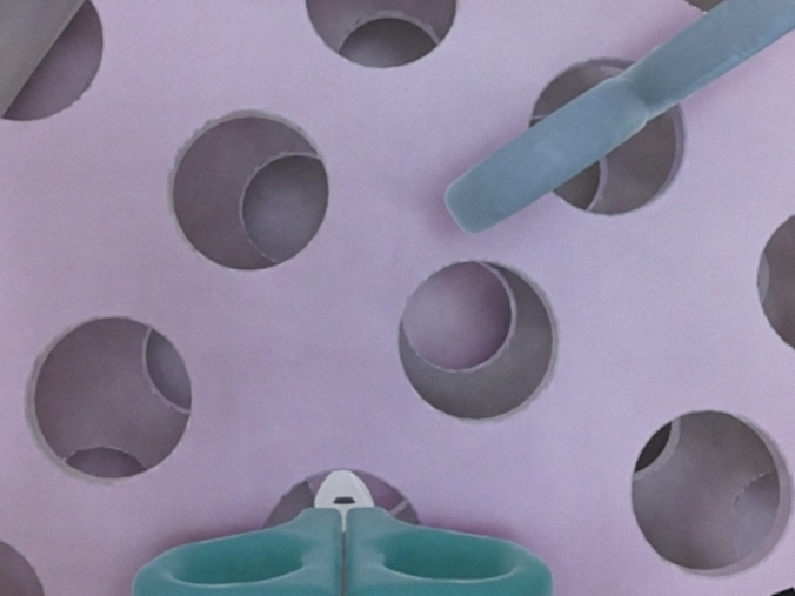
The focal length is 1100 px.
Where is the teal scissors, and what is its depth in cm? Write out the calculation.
Location: (458, 577)
Edges: (142, 567), (539, 558)
Apparent size = √((539 − 142)² + (567 − 558)²) = 397 px
True size ≈ 5.3 cm
Distance from the camera = focal length × true size / apparent size = 1100 × 5.3 / 397 = 14.7 cm
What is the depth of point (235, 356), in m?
0.173
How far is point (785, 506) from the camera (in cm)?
17.5
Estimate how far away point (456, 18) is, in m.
0.180
